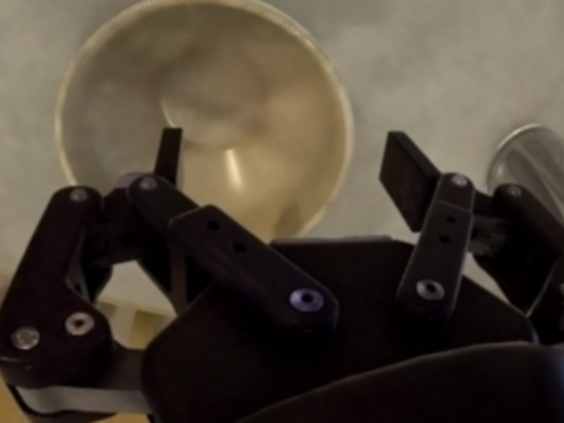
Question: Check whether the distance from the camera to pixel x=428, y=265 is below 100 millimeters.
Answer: Yes

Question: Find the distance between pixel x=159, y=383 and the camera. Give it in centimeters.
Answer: 6.7 centimeters

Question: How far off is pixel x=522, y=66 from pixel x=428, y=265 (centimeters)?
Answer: 25.4 centimeters

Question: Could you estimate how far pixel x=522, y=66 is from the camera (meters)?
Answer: 0.266 meters

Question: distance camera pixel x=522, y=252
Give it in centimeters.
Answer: 12.4 centimeters

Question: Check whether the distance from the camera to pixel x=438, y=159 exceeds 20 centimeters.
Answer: Yes

